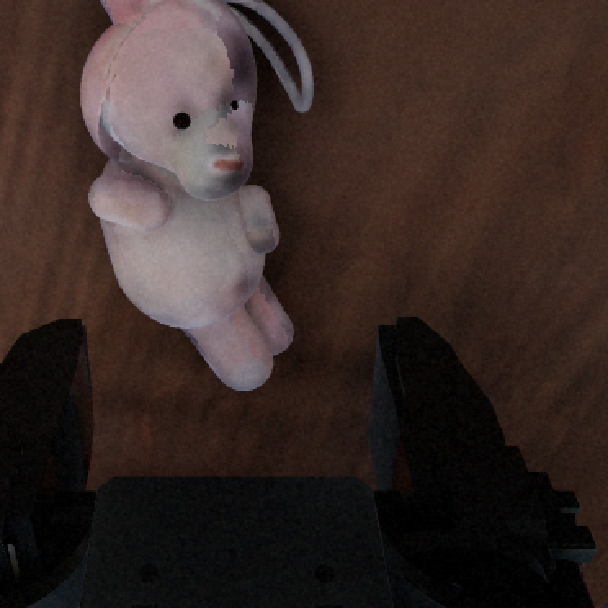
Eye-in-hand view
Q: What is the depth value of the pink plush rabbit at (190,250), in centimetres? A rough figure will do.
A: around 17 centimetres
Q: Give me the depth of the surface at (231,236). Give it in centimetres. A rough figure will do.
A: around 18 centimetres
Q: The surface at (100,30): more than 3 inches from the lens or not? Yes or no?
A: yes
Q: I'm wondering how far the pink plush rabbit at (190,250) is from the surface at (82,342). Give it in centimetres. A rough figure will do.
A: around 4 centimetres
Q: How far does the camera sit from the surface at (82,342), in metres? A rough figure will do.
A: around 0.15 metres
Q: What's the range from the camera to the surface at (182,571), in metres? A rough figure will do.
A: around 0.08 metres
